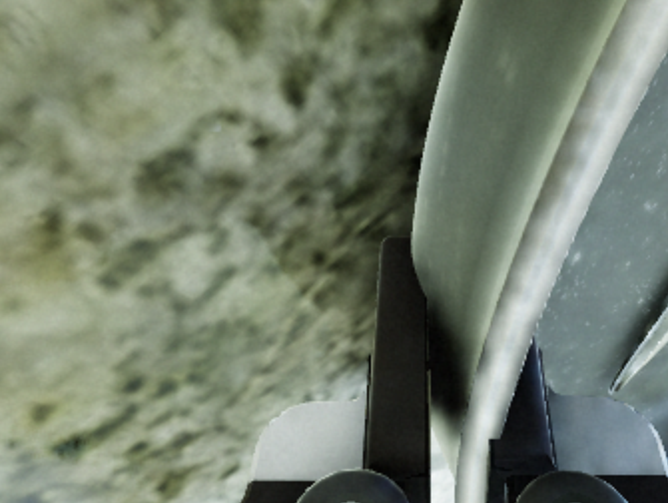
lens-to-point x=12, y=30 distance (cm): 6.6
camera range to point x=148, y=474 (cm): 11.6
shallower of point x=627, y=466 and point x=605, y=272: point x=627, y=466
